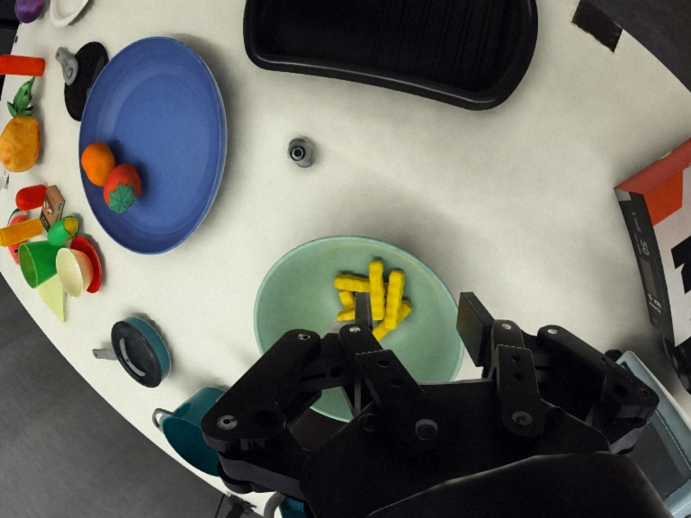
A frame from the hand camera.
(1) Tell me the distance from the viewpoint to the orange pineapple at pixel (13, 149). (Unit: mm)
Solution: 351 millimeters
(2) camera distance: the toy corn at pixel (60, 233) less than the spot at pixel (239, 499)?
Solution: yes
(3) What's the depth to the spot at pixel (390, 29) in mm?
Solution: 252 millimeters
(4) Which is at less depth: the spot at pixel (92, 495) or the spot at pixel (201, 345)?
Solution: the spot at pixel (201, 345)
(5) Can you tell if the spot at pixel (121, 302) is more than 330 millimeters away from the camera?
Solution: yes
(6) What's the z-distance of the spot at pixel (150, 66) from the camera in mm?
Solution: 311 millimeters
